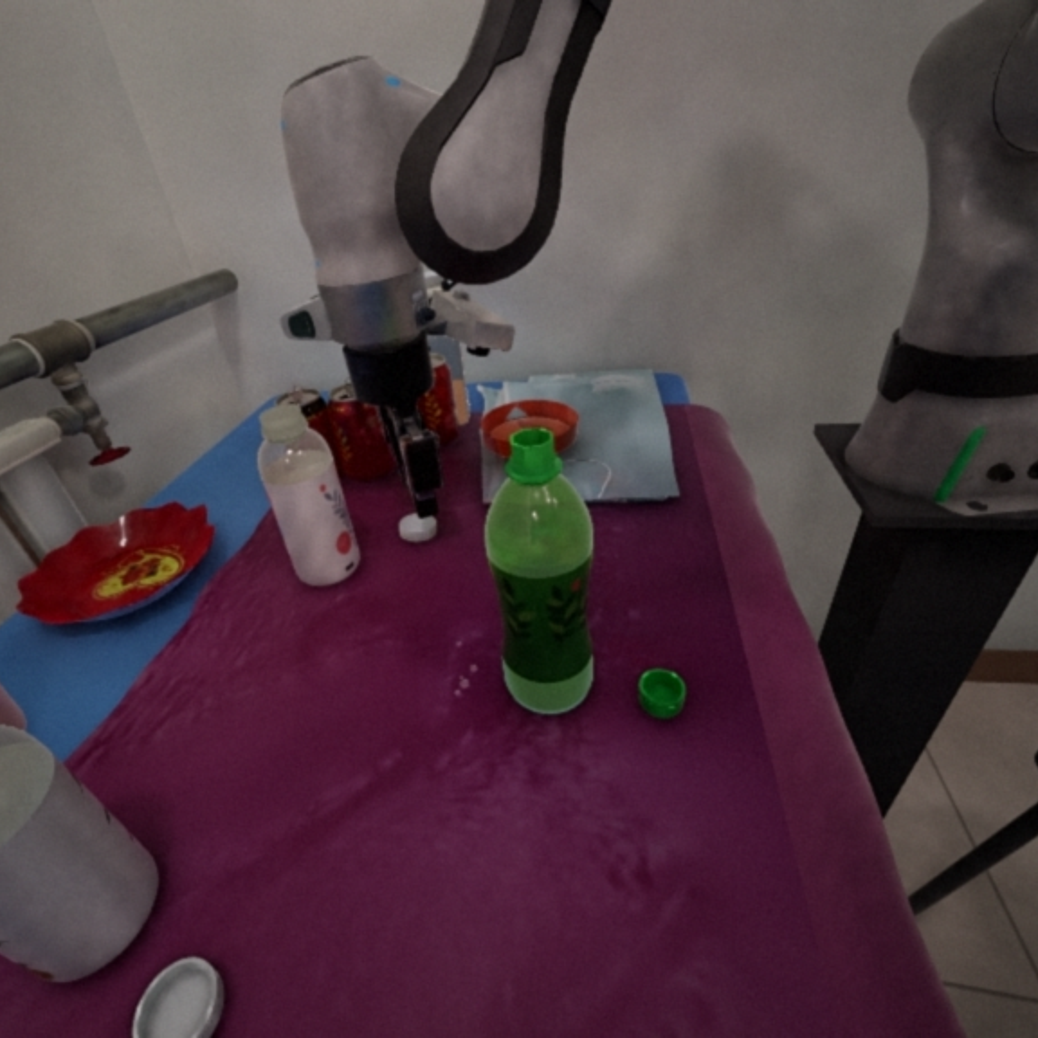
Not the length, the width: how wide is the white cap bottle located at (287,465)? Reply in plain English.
It's about 6.4 cm across.
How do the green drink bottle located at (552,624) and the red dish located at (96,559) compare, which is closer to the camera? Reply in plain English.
The green drink bottle is closer to the camera.
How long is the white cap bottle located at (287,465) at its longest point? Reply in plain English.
My estimate is 17.3 cm.
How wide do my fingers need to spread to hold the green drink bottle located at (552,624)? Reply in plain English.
6.0 cm, roughly.
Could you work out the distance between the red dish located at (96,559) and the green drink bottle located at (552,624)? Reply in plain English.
The distance is about 55.1 cm.
